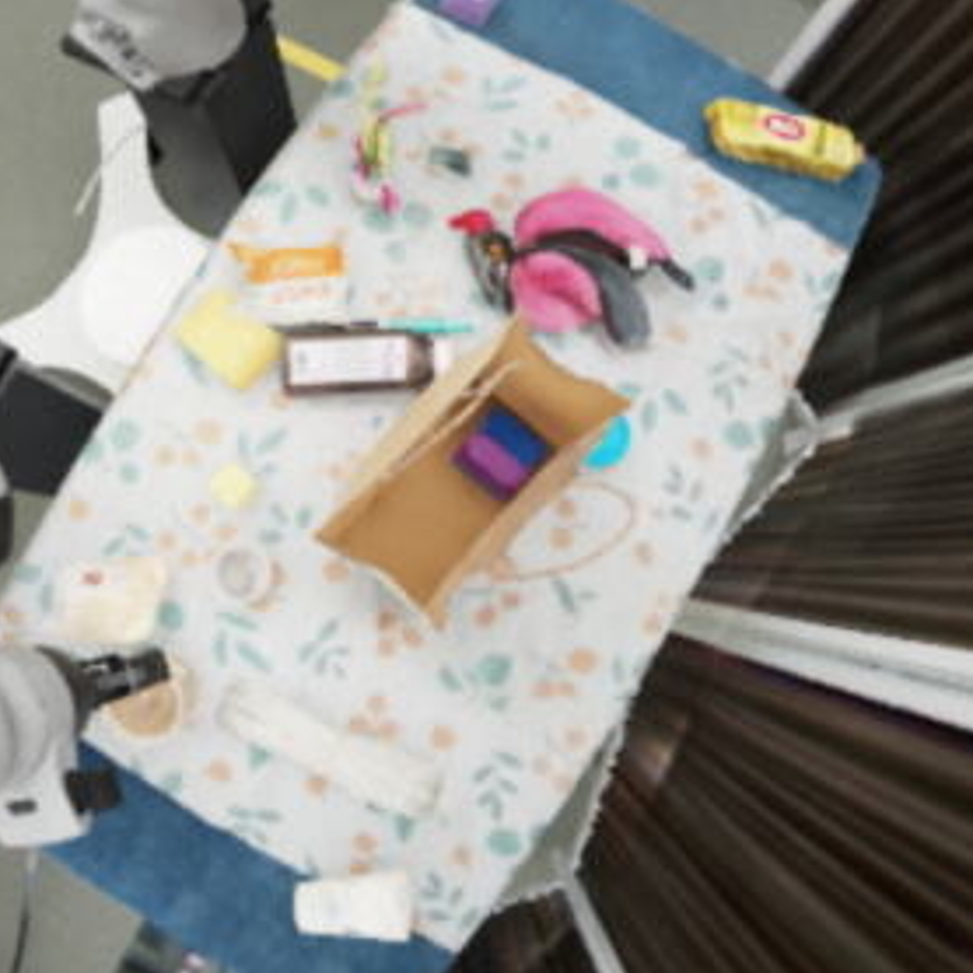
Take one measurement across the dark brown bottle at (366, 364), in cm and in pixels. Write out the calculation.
Physical size ~ 14.4 cm
Opposite edges: (280, 364), (433, 364)
Apparent size = 433 - 280 = 153 px
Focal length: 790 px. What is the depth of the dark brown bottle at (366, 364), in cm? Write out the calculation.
Distance from the camera = focal length * physical size / apparent size = 790 * 14.4 / 153 = 74.4 cm
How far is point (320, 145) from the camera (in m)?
0.796
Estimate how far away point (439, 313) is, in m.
0.778
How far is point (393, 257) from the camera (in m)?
0.784
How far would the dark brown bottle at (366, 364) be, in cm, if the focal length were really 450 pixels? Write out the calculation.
Distance from the camera = focal length * physical size / apparent size = 450 * 14.4 / 153 = 42.4 cm
